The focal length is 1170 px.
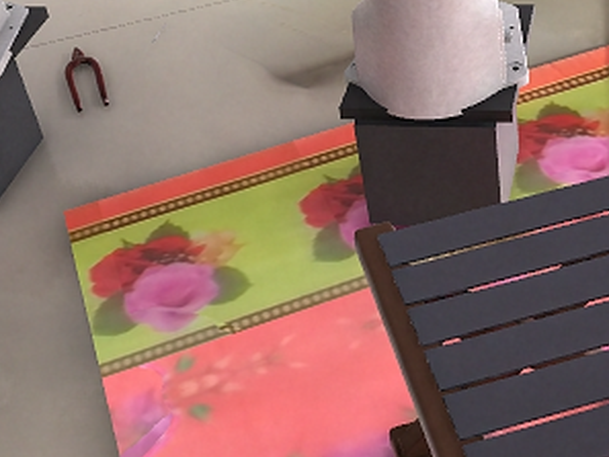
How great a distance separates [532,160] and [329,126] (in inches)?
9.94

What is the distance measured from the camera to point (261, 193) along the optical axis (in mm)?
1291

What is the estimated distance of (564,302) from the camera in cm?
74.1

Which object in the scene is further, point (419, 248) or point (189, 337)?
point (189, 337)

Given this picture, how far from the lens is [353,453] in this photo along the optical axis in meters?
0.99

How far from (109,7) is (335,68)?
407 millimetres

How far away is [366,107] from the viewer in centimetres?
113.5

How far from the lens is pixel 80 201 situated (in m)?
1.34

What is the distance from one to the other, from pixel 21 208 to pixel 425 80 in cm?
51.3

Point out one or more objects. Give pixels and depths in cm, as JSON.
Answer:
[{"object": "dark pliers", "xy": [93, 62], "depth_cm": 156.2}]

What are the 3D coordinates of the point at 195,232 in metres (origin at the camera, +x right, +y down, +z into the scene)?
(-0.115, 0.004, 1.257)

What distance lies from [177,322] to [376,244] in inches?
15.08

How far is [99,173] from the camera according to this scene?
1374mm

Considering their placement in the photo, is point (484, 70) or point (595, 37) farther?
point (595, 37)

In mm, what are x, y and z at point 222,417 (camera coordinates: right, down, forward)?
(-72, 167, 1045)

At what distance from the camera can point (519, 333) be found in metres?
0.73

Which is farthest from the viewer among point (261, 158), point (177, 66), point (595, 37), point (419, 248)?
point (177, 66)

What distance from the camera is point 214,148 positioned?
54.17 inches
